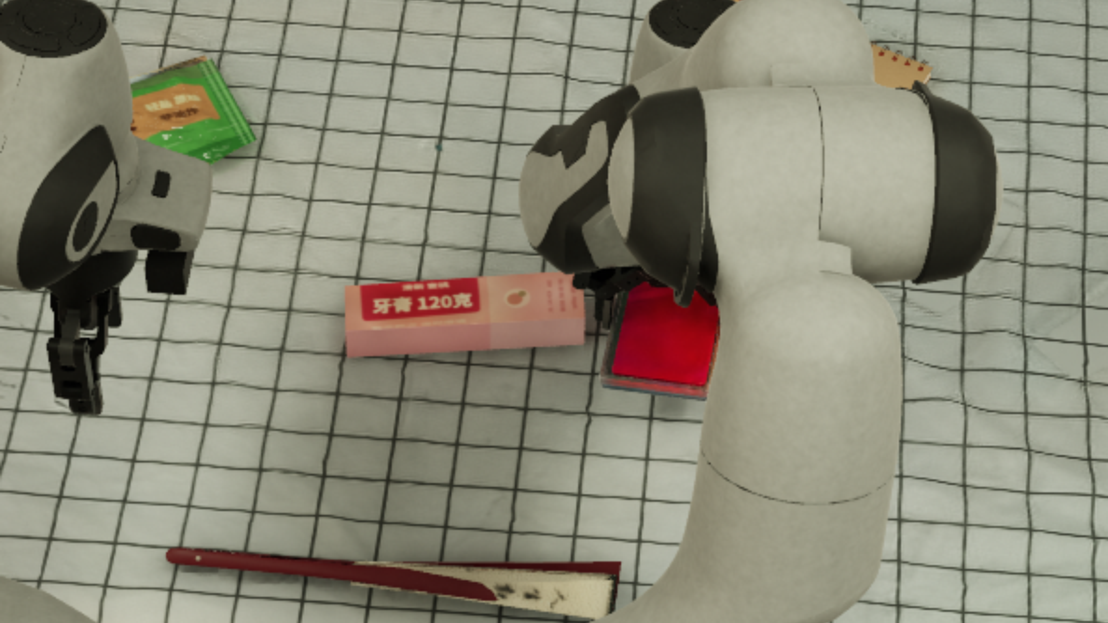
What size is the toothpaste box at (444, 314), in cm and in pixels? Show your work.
Actual span ≈ 18.2 cm
Edge pixels: (345, 320), (583, 307)
Span in the image = √((583 − 345)² + (320 − 307)²) = 238 px
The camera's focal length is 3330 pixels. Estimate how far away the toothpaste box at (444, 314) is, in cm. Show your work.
Distance from the camera = focal length × actual span / span in the image = 3330 × 18.2 / 238 = 254.6 cm
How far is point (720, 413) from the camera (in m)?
1.811
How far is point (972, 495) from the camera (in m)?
2.503
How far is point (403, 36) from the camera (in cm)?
276.7
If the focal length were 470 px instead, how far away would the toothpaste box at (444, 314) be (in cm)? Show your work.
Distance from the camera = focal length × actual span / span in the image = 470 × 18.2 / 238 = 35.9 cm
